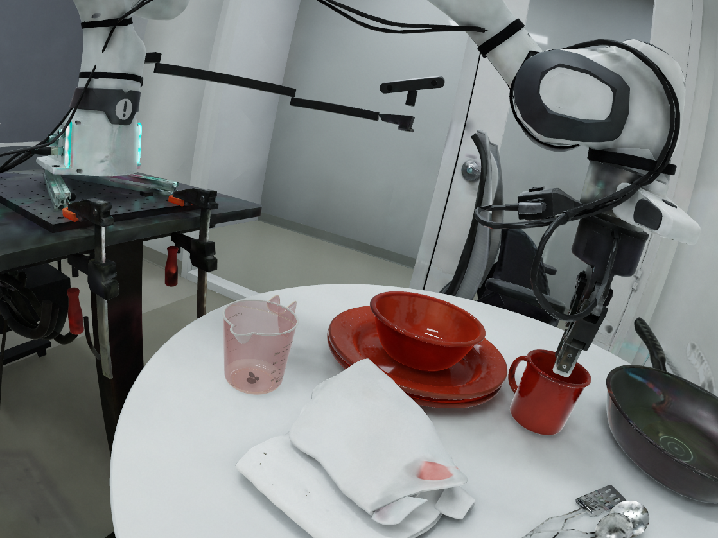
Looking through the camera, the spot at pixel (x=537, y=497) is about thirty-six centimetres away.
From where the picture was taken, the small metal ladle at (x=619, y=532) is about twenty-nine centimetres away.
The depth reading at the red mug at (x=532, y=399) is forty-seven centimetres.
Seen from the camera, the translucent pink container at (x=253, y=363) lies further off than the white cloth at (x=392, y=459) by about ten centimetres.
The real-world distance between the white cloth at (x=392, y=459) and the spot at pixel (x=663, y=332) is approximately one hundred sixty-one centimetres.
